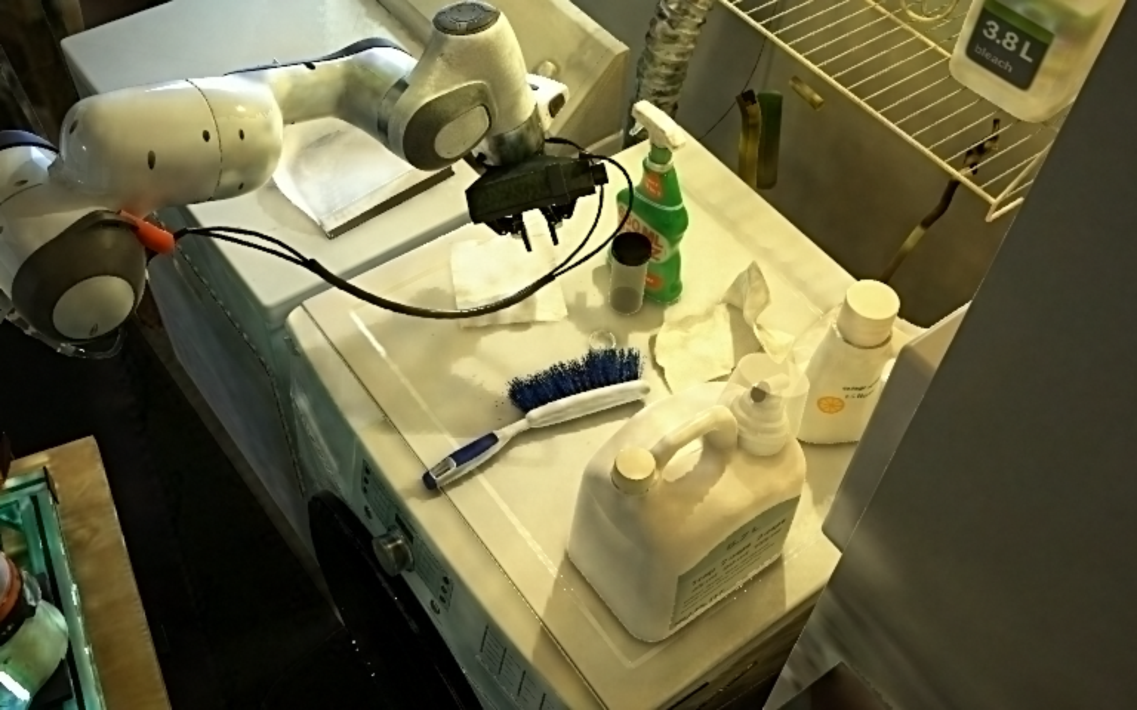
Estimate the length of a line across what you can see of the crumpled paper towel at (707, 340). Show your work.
Real size ≈ 14.3 cm
Opposite edges: (657, 366), (760, 313)
Size in pixels = √((760 − 657)² + (366 − 313)²) = 116 px
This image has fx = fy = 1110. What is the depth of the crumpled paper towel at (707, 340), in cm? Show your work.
Depth = focal length × real size / size in pixels = 1110 × 14.3 / 116 = 136.8 cm
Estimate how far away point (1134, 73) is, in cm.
36.8
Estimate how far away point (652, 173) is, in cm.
133.7
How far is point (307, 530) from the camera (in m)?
2.171
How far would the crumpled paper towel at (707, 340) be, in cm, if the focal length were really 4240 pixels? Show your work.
Depth = focal length × real size / size in pixels = 4240 × 14.3 / 116 = 522.7 cm
